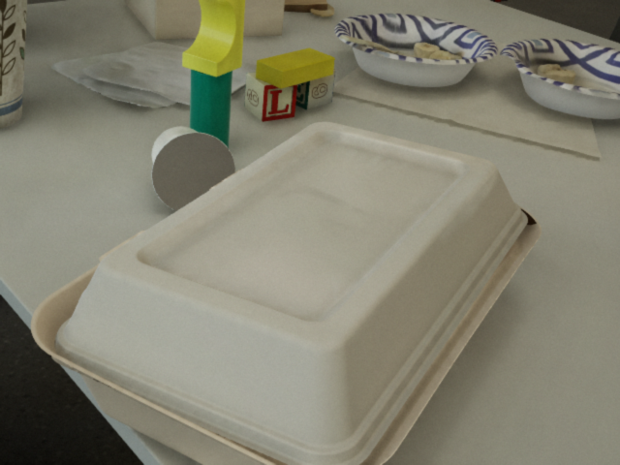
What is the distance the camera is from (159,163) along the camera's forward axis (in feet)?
1.58

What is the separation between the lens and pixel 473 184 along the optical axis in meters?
0.39

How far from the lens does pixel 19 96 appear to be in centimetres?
58.7

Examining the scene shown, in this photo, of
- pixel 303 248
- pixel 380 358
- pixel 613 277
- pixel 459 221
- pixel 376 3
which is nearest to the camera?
pixel 380 358

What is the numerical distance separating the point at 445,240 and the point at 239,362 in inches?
4.52

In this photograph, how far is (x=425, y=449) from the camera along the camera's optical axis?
1.140 ft

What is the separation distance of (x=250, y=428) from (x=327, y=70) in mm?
420

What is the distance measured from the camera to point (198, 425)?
0.923 ft

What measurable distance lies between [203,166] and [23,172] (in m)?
0.13

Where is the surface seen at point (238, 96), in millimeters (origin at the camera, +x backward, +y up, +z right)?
(-680, 114, -59)

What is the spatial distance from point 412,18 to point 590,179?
29.0cm

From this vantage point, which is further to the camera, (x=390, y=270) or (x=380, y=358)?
(x=390, y=270)

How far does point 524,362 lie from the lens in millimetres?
406

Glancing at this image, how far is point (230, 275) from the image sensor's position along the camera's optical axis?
0.32 metres

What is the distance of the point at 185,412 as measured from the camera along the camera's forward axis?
29.2 cm

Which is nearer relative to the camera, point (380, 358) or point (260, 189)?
point (380, 358)

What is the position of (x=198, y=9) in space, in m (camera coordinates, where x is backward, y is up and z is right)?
(-0.788, 0.216, -0.108)

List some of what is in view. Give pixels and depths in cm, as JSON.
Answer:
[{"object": "yellow block", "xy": [224, 18], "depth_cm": 54.3}, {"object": "napkin", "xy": [131, 67], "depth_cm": 69.8}, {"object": "takeout container", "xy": [201, 363], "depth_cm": 29.1}]
